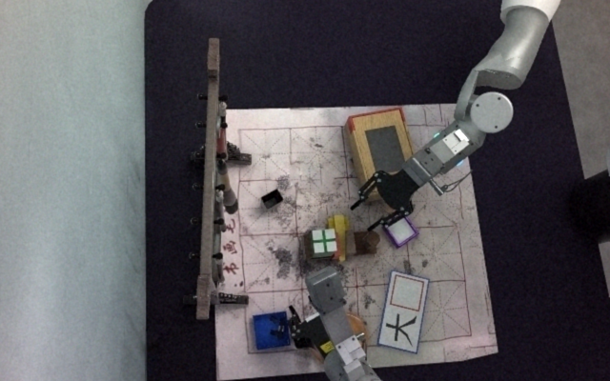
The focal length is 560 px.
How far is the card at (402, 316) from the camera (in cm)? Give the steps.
True size ≈ 13.6 cm
Edges: (396, 349), (411, 274)
Size in the image = √((411 - 396)² + (349 - 274)²) = 76 px
Distance = focal length · true size / size in the image = 560 · 13.6 / 76 = 100.2 cm
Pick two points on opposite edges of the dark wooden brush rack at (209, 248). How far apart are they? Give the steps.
True size ≈ 38.9 cm
Edges: (215, 38), (215, 304)
Size in the image = 304 - 38 = 266 px
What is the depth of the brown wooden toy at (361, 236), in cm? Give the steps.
True size ≈ 6.0 cm
Edges: (345, 237), (379, 236)
Size in the image = √((379 - 345)² + (237 - 236)²) = 34 px
Distance = focal length · true size / size in the image = 560 · 6.0 / 34 = 98.8 cm
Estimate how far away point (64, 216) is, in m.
0.54
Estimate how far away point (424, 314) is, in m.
1.02
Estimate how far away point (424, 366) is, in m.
1.00
